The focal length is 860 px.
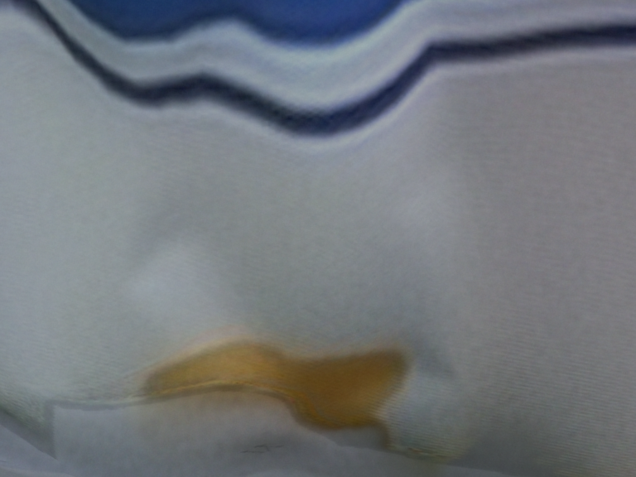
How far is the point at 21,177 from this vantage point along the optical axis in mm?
207

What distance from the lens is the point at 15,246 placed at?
217 mm

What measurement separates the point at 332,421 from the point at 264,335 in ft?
0.184

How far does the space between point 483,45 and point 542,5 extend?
0.016m

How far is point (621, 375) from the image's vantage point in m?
0.246

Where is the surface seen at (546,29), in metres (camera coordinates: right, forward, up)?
(0.049, 0.185, 0.045)

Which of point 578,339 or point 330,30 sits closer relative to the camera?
point 330,30

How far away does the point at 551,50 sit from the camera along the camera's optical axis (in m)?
0.187

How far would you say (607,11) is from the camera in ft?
0.584

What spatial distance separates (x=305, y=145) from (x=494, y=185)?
0.162 feet

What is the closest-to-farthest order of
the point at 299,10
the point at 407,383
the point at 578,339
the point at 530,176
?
1. the point at 299,10
2. the point at 530,176
3. the point at 578,339
4. the point at 407,383

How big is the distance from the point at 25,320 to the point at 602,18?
0.532ft

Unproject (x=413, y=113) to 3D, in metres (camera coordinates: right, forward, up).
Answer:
(0.023, 0.204, 0.030)

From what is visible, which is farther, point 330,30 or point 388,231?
point 388,231

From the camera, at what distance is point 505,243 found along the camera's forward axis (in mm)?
224

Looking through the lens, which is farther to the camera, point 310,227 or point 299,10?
point 310,227

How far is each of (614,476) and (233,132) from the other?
17.1 centimetres

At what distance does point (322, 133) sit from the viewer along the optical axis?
0.656 feet

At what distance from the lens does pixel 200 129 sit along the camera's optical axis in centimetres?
20.0

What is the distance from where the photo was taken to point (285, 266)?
0.722 ft

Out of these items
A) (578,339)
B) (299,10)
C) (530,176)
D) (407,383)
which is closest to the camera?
(299,10)

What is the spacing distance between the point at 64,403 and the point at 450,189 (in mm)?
129

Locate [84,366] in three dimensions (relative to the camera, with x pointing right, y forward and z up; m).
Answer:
(-0.065, 0.241, -0.036)
